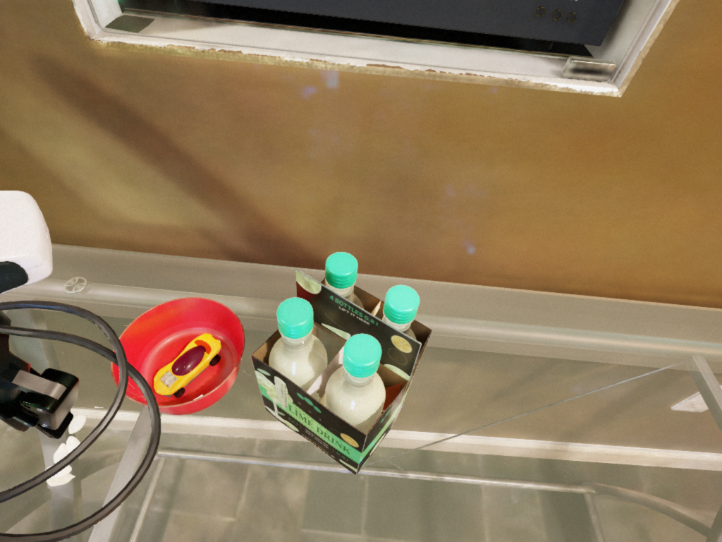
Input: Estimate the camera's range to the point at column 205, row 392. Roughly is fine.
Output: 41 cm.
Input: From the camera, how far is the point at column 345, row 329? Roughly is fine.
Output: 32 cm.
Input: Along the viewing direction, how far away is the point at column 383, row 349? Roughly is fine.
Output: 31 cm.
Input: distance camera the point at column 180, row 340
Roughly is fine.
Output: 44 cm.
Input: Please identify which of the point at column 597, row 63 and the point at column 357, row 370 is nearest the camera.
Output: The point at column 357, row 370.
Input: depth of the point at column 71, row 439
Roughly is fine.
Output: 37 cm.
